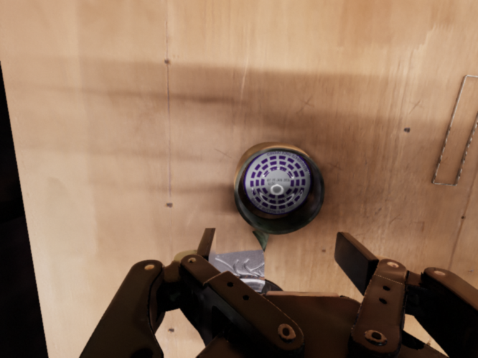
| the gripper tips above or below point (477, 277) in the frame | Above. |
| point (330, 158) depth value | 216 mm. |
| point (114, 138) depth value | 212 mm. |
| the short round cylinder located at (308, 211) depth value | 212 mm. |
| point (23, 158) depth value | 216 mm. |
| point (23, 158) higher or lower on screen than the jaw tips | Higher. |
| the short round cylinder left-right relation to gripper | Right. |
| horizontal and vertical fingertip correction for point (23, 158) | 234 mm to the left, 50 mm up. |
